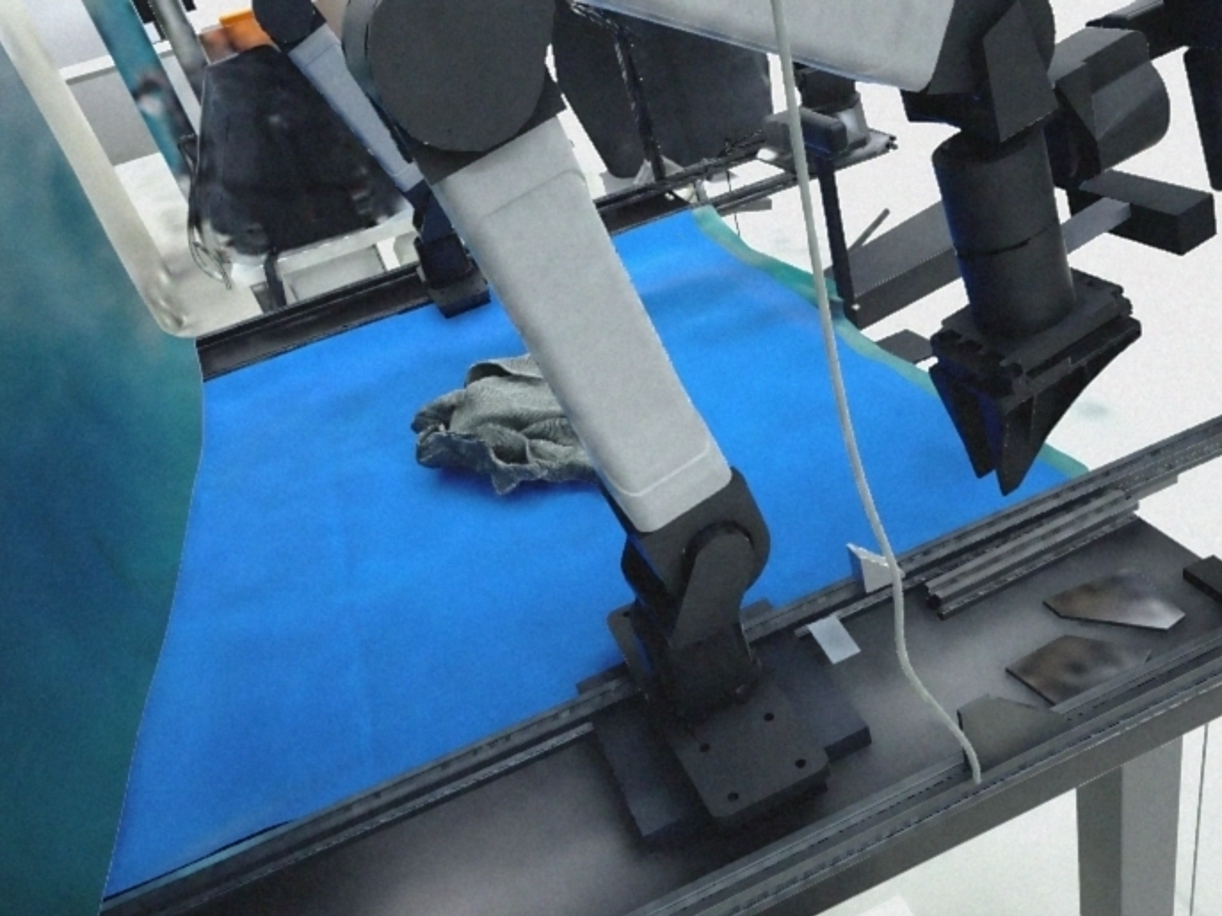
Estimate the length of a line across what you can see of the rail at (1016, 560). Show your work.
Real size ≈ 16.2 cm
Edge pixels: (926, 606), (1138, 500)
Apparent size = √((1138 - 926)² + (606 - 500)²) = 237 px
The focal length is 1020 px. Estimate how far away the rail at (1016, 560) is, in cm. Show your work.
Depth = focal length × real size / apparent size = 1020 × 16.2 / 237 = 69.7 cm
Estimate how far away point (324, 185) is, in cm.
185.9
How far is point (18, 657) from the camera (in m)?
0.670
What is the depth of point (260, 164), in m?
1.803
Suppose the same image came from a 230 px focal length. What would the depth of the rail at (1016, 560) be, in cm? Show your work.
Depth = focal length × real size / apparent size = 230 × 16.2 / 237 = 15.7 cm
